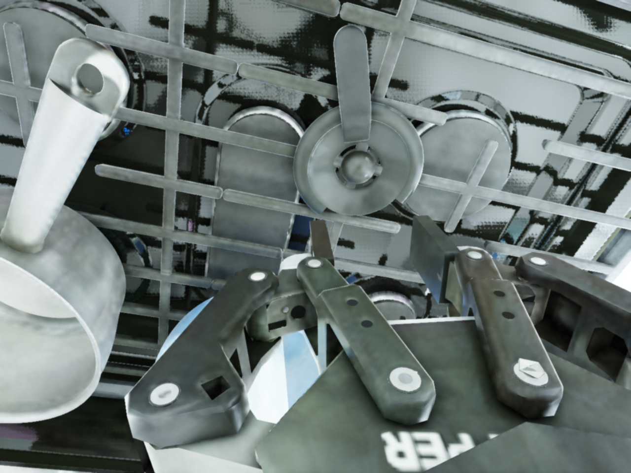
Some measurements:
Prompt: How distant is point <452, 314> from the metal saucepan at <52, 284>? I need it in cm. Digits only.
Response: 25

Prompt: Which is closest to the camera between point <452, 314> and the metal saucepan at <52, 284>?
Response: point <452, 314>

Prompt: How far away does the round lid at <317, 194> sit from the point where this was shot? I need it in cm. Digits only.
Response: 32

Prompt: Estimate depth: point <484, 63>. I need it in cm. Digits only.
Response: 33

